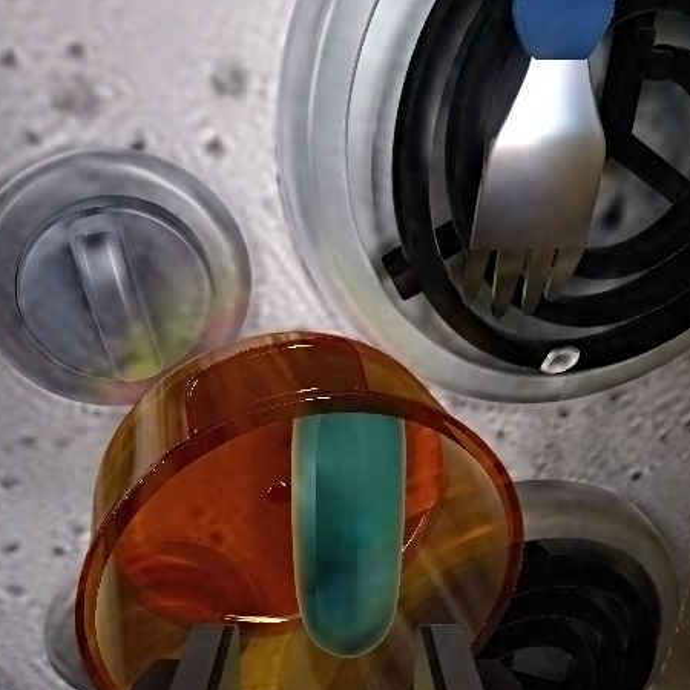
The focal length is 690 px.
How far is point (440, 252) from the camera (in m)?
0.14
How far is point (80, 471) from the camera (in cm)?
15.9
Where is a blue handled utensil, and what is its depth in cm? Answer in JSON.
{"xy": [561, 155], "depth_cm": 12.5}
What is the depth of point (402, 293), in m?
0.14
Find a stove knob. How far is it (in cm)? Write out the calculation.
Location: (101, 295)
Endpoints: (16, 288), (212, 288)
Span in the image = 212 − 16 = 196 px
True span ≈ 3.5 cm
Distance from the camera = focal length × true span ÷ span in the image = 690 × 3.5 ÷ 196 = 12.3 cm
